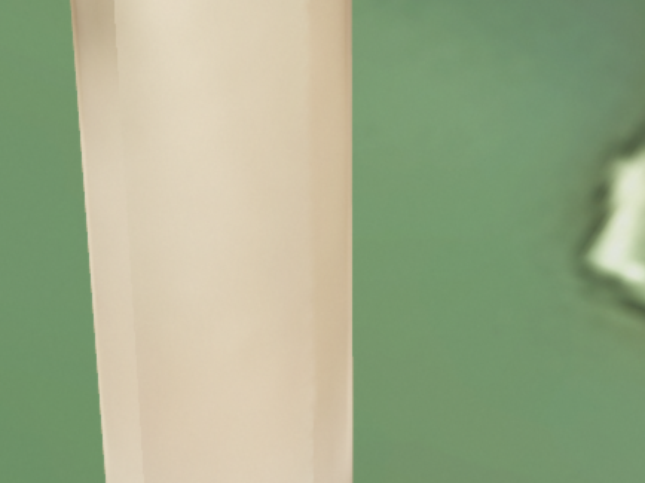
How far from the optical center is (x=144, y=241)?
129 millimetres

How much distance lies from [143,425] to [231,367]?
0.014 meters

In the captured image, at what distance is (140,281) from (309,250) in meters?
0.019

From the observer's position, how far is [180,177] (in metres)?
0.124

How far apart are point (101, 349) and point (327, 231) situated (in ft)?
0.102

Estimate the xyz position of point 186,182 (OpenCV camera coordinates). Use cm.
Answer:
(-1.5, -0.6, 12.4)

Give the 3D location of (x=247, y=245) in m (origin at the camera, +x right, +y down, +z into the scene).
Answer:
(-0.008, 0.000, 0.127)

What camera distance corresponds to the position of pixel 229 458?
0.445 feet

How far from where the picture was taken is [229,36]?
0.120 m

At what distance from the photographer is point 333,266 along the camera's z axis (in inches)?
5.37

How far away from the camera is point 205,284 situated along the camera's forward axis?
12.8 cm

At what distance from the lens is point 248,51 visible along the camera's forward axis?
0.120 metres

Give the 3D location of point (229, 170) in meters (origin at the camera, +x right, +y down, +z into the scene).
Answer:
(-0.010, -0.008, 0.124)

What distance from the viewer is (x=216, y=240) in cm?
12.7

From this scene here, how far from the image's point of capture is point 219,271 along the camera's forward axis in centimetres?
12.8

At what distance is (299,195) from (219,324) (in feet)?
0.056

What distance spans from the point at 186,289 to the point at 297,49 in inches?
1.15
